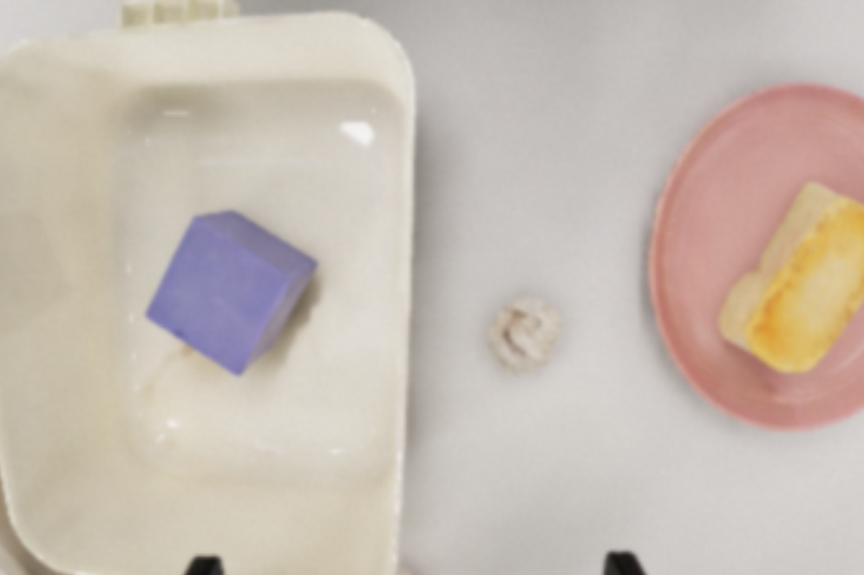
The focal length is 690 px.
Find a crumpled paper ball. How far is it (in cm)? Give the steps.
Location: (529, 334)
Endpoints: (504, 367), (543, 302)
Size in pixels = √((543 − 504)² + (367 − 302)²) = 76 px
True size ≈ 4.1 cm
Depth = focal length × true size ÷ size in pixels = 690 × 4.1 ÷ 76 = 37.2 cm
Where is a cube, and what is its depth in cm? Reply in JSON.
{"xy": [248, 266], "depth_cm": 32.0}
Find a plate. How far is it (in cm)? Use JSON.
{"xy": [841, 144], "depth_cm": 33.6}
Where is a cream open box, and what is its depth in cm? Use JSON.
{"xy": [76, 253], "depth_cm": 33.4}
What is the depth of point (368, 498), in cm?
37.3
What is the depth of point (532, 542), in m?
0.414
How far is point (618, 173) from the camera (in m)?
0.359
